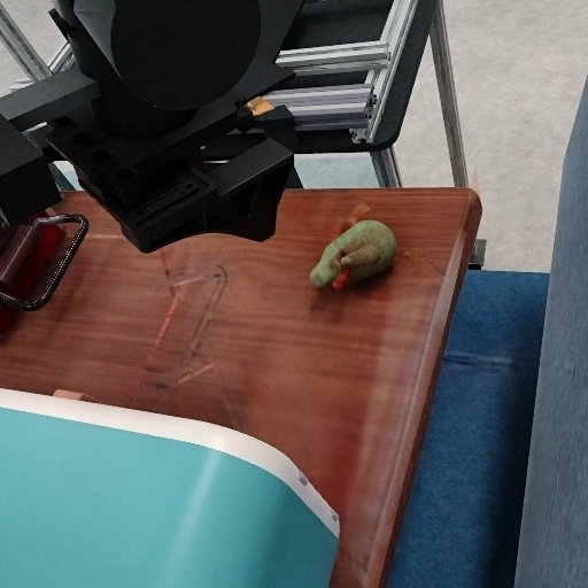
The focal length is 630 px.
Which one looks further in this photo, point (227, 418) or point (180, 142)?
point (227, 418)

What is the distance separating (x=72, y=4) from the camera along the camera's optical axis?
0.243 metres

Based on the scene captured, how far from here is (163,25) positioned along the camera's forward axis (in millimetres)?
216

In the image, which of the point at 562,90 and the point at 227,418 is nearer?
the point at 227,418

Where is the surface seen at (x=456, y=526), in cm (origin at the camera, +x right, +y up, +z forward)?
(14.0, -20.0, 54.0)

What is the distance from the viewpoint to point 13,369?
1.754 ft

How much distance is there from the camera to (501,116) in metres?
1.492

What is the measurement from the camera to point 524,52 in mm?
1599

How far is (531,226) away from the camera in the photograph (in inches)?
50.56

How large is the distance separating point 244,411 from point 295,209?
188 mm

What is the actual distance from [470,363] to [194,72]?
18.44 inches

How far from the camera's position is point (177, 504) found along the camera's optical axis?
24.3cm

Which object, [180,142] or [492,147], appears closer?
[180,142]

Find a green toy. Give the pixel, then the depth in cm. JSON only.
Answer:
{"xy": [351, 264], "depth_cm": 44.6}

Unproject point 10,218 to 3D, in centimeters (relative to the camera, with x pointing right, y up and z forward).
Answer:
(-12.1, 3.2, 26.8)

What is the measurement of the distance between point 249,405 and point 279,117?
28.8cm

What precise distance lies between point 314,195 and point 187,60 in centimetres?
31.9

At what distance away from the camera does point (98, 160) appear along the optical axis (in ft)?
1.040
